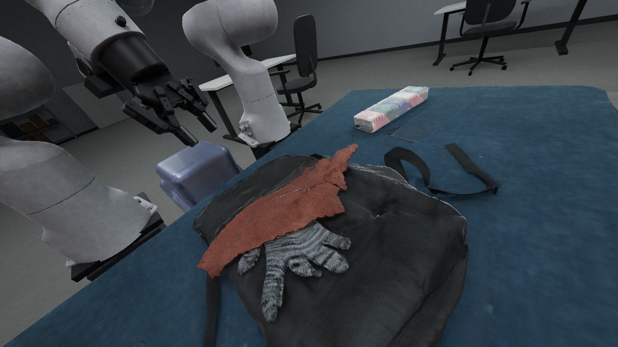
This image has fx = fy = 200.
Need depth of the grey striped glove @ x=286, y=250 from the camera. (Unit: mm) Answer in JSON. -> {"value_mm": 261}
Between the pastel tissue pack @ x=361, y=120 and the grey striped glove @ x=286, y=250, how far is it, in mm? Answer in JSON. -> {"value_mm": 452}
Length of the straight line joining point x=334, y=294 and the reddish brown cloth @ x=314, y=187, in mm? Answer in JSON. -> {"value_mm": 174}
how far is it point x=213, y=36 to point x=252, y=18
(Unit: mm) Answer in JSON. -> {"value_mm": 112}
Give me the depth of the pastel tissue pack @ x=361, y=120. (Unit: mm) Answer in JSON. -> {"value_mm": 579}
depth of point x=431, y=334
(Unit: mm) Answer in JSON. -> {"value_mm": 177}
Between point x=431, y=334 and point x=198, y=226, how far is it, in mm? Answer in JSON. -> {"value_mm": 371}
